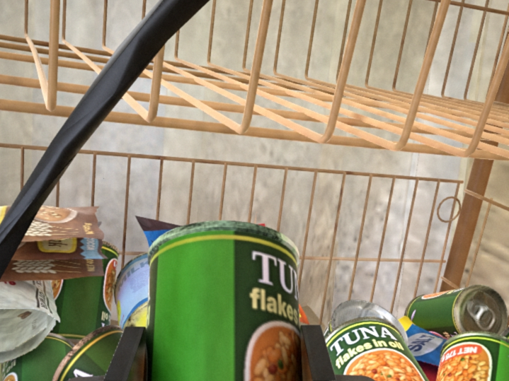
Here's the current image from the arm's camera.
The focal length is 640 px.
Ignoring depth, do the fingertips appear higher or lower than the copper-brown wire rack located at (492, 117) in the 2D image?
lower

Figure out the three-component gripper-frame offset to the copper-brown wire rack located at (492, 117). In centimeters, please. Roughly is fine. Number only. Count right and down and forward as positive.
18, -5, 25

